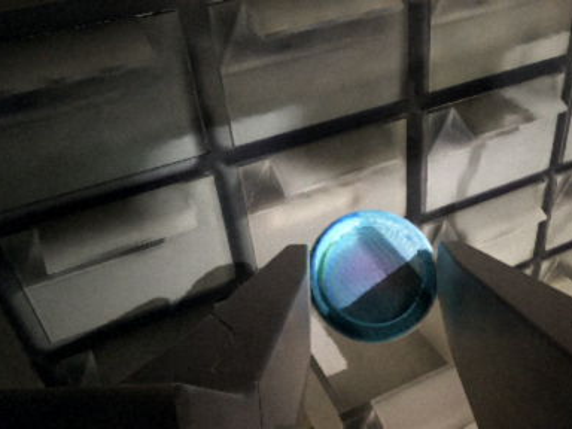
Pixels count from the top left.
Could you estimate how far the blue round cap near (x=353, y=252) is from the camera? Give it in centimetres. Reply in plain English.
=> Maybe 10.7 cm.
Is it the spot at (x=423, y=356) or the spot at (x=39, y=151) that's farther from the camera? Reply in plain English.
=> The spot at (x=423, y=356) is deeper.
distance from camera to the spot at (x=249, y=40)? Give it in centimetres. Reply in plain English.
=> I'd estimate 11.6 cm.
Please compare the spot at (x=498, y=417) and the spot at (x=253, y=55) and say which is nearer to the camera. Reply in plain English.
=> The spot at (x=498, y=417) is closer.
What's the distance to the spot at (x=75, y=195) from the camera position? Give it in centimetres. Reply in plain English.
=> Approximately 11.9 cm.
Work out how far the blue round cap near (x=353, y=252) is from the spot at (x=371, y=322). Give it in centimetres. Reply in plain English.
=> Close to 1.4 cm.
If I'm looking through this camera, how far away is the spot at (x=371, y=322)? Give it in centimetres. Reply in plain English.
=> 10.6 cm from the camera.
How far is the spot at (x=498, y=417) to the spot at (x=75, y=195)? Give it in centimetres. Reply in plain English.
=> I'd say 9.1 cm.
